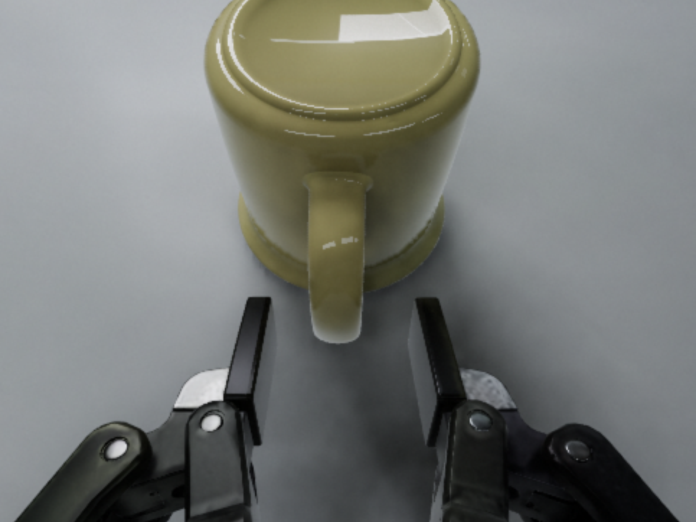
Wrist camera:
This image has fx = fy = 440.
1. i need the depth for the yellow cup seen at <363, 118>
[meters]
approx. 0.116 m
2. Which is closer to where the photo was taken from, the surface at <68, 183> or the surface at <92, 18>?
the surface at <68, 183>
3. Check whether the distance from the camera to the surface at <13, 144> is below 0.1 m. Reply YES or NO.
NO
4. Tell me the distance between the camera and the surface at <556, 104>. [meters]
approx. 0.243 m
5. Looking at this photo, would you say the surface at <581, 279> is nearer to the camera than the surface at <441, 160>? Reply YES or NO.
NO
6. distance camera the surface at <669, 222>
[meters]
approx. 0.207 m
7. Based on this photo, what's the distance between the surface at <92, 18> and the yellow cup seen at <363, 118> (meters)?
approx. 0.254 m
